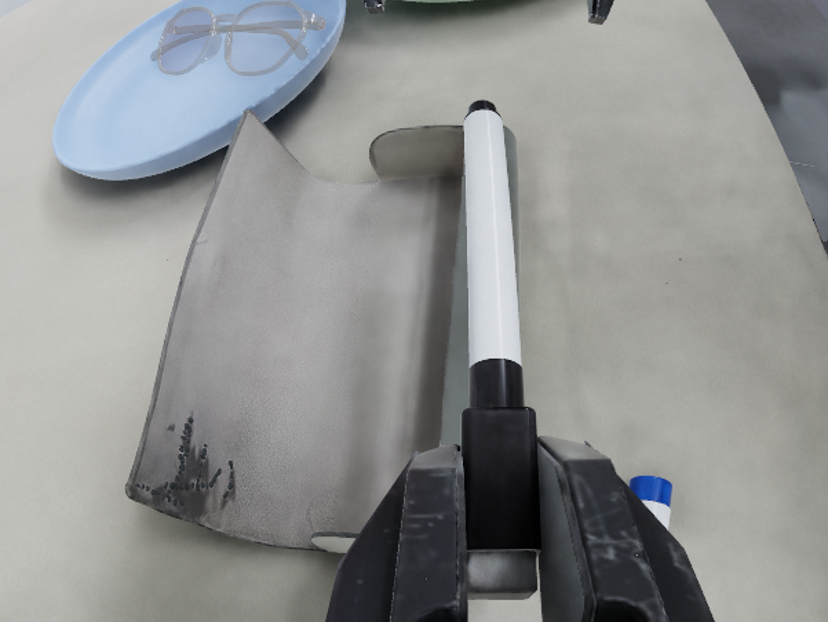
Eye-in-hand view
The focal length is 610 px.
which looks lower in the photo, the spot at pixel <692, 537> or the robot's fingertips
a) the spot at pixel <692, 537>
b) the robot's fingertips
a) the spot at pixel <692, 537>
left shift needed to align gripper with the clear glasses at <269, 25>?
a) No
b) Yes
b) Yes
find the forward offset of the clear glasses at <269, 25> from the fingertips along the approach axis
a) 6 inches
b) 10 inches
b) 10 inches
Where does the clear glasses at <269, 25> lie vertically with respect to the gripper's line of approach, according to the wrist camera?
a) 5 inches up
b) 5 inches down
a) 5 inches up
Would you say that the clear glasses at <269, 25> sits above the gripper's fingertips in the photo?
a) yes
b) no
a) yes
